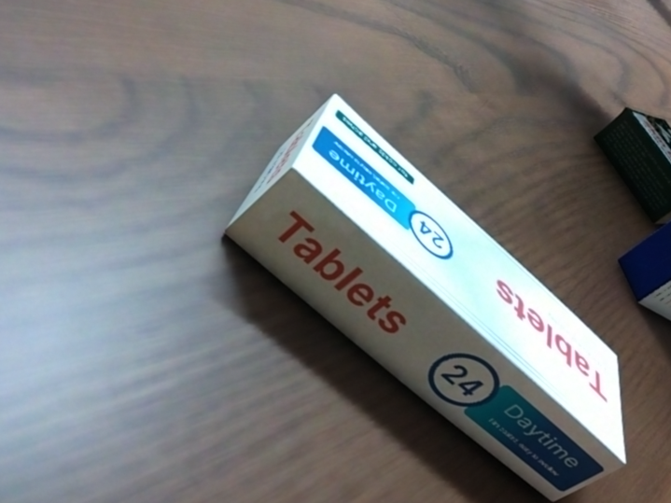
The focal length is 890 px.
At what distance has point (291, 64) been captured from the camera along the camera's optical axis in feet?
1.008

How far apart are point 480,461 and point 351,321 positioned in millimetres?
54

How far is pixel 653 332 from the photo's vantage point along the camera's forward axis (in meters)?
0.383

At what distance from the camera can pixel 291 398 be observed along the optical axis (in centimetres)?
20.7

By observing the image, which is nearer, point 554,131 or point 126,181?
point 126,181

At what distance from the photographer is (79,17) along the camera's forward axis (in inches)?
9.53

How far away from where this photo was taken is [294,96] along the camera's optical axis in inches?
11.62

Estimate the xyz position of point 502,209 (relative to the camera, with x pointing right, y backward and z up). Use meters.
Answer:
(0.067, -0.354, 0.017)

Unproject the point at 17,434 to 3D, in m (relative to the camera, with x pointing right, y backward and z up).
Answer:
(-0.055, -0.157, -0.032)

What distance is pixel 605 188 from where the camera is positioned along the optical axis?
46.0cm

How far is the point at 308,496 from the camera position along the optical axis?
0.632 ft

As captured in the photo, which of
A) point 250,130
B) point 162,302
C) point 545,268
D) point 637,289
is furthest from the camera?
point 637,289

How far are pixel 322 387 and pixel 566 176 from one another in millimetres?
251

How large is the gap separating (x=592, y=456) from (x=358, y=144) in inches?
4.13

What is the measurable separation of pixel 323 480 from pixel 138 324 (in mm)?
53

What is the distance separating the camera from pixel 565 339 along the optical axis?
253 mm

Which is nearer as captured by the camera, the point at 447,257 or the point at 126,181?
the point at 126,181
